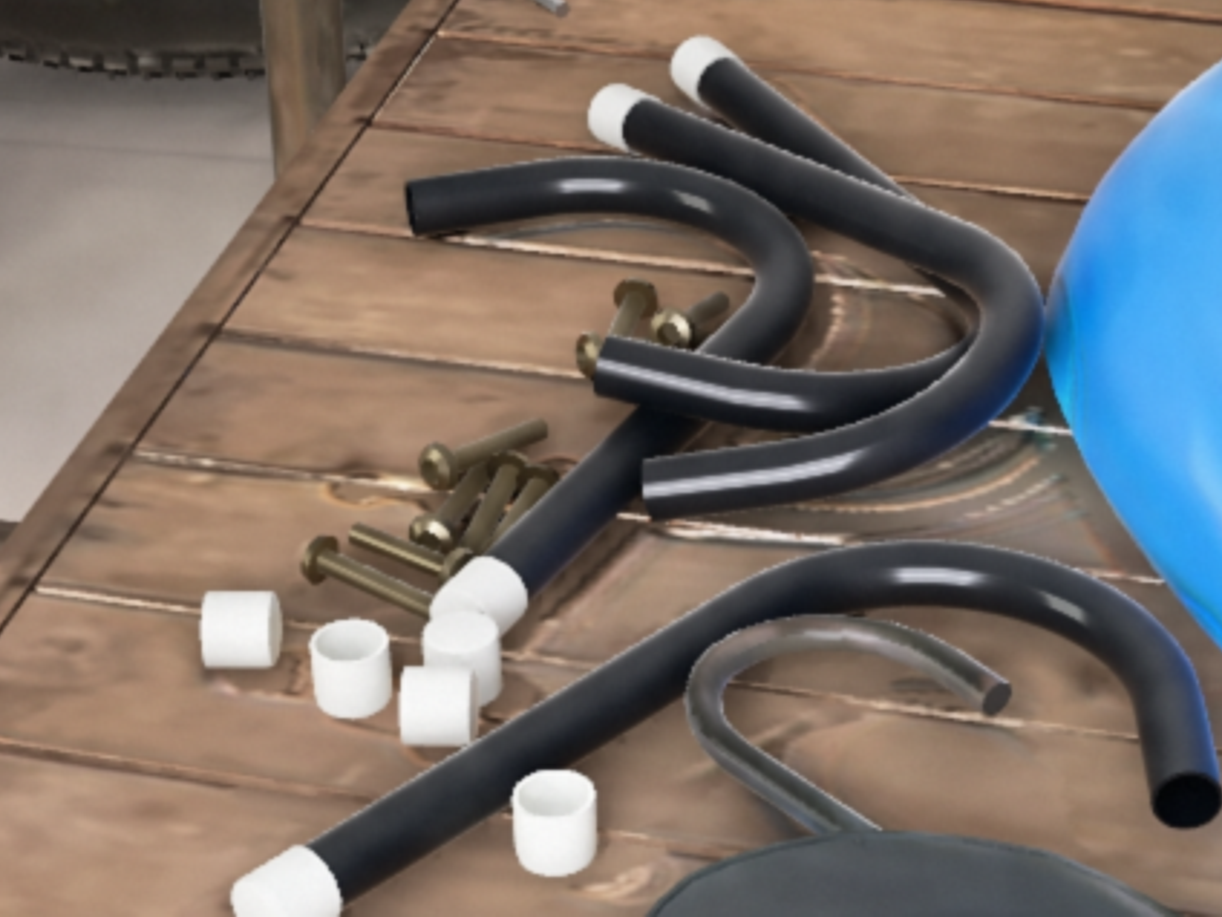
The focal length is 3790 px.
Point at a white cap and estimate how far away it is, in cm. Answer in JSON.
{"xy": [341, 644], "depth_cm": 70.4}
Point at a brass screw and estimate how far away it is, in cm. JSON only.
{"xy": [384, 546], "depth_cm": 73.8}
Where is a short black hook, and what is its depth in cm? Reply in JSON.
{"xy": [943, 416], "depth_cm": 74.5}
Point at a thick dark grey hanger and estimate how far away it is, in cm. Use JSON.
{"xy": [773, 880], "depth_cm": 63.5}
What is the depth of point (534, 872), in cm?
65.8
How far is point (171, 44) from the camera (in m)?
1.639
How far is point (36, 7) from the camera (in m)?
1.632
